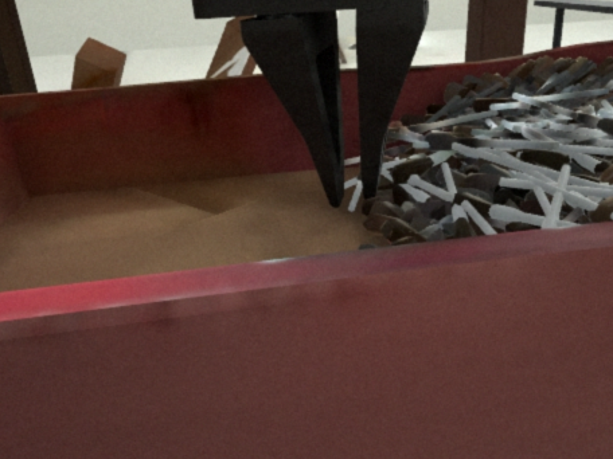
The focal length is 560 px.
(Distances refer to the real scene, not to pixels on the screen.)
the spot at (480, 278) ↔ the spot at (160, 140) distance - 215 millimetres
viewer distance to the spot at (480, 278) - 73 millimetres
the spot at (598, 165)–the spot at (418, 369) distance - 137 millimetres
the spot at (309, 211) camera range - 216 millimetres
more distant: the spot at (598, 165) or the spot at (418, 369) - the spot at (598, 165)
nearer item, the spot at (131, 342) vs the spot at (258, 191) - the spot at (131, 342)
